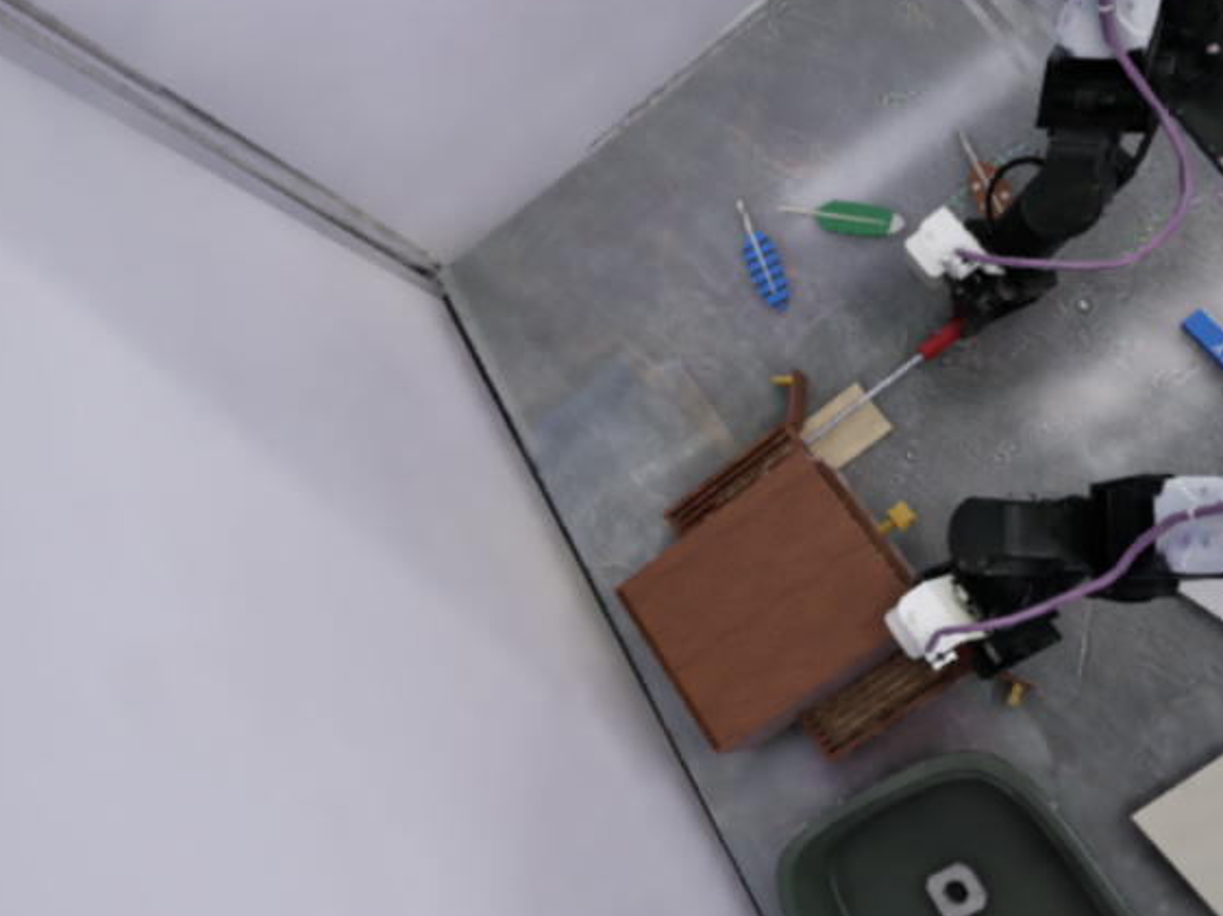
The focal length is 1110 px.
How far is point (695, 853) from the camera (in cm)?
113.5
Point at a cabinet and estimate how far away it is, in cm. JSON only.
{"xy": [780, 564], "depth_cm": 99.6}
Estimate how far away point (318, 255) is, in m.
1.201
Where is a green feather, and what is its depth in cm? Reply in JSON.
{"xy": [871, 225], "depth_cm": 111.1}
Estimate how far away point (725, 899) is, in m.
1.134
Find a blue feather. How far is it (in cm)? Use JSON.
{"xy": [760, 253], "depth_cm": 116.0}
